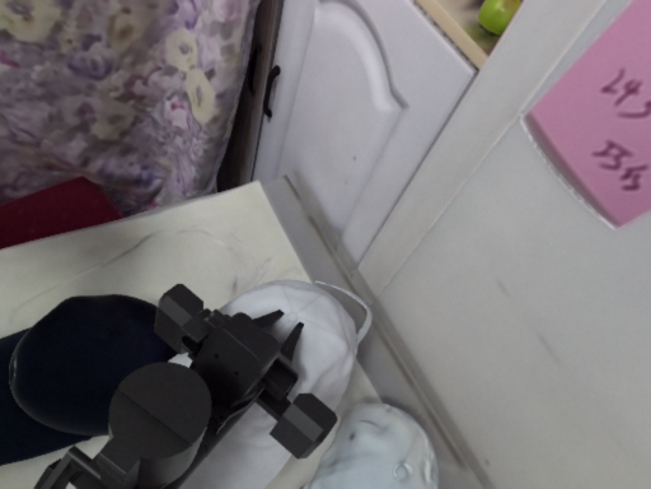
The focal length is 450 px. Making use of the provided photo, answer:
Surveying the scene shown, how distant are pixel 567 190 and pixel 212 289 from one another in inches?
20.33

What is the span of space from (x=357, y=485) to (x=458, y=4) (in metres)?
0.558

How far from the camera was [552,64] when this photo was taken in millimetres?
405

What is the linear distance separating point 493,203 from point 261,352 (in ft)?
1.067

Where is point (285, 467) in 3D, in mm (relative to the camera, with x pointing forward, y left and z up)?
(601, 54, -299)

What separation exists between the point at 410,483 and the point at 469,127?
0.410 meters

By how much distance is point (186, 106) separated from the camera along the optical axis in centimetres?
92.7

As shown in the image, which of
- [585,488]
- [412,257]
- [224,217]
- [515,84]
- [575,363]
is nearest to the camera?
[515,84]

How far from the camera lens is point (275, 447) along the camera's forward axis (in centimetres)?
47.2

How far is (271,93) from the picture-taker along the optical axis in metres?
0.934

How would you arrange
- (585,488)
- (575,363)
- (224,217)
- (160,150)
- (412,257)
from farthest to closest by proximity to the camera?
(160,150) → (224,217) → (412,257) → (585,488) → (575,363)

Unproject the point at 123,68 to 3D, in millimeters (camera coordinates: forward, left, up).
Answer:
(814, 367, 320)

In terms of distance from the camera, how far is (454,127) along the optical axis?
525mm

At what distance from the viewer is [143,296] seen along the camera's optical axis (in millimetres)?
682

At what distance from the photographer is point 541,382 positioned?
0.528 meters

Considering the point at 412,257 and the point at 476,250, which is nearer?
the point at 476,250

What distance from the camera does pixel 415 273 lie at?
676 mm

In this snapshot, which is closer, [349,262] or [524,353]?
[524,353]

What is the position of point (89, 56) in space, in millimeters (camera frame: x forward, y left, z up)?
(759, 400, 318)

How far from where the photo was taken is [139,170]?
105.6cm

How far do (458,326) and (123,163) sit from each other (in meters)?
0.807

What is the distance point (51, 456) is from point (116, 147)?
64.2 cm

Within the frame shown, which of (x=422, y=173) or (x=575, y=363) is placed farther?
(x=422, y=173)
